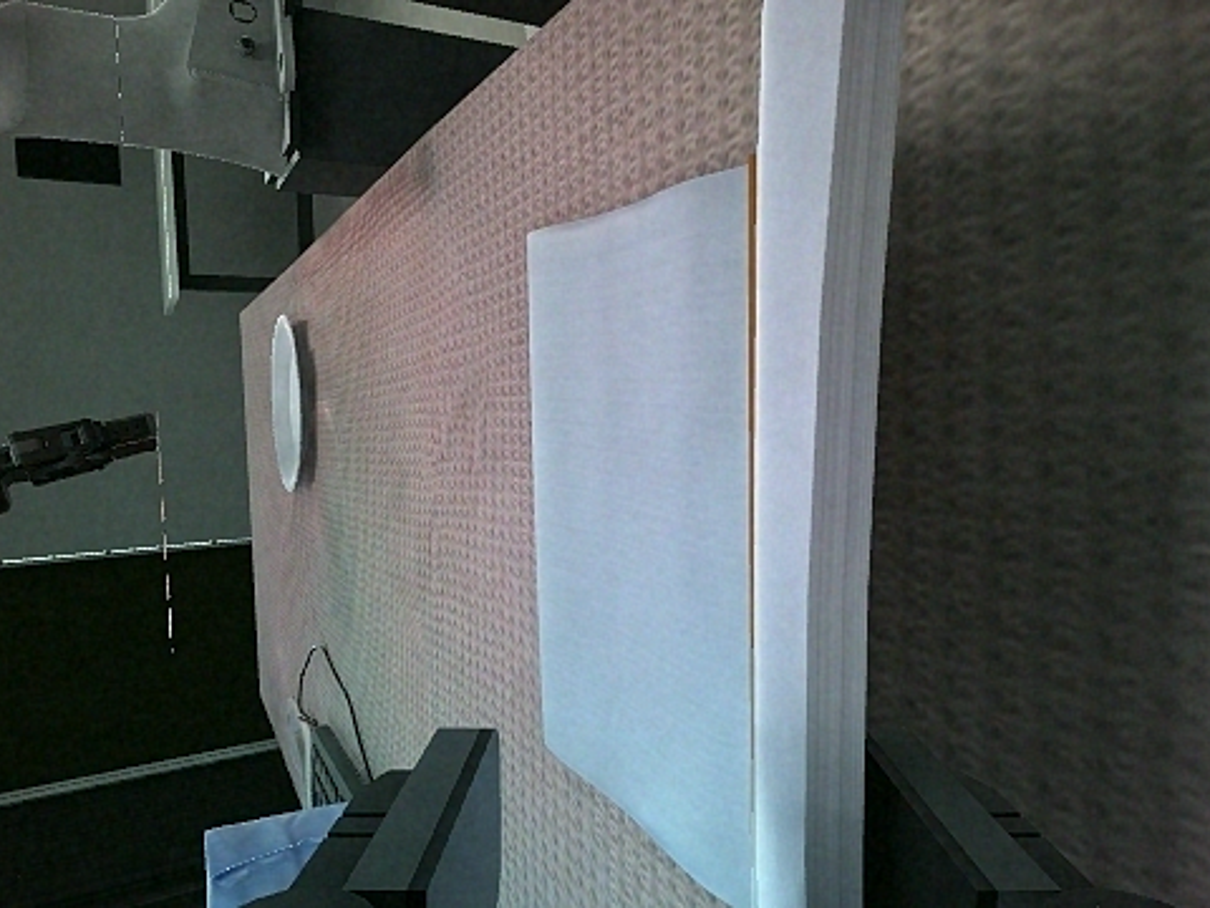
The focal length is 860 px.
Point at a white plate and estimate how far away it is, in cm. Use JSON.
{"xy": [286, 369], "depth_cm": 90.1}
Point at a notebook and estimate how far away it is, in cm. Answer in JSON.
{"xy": [694, 530], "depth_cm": 25.4}
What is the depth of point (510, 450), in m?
0.39
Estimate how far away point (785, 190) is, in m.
0.10
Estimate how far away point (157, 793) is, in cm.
149.5
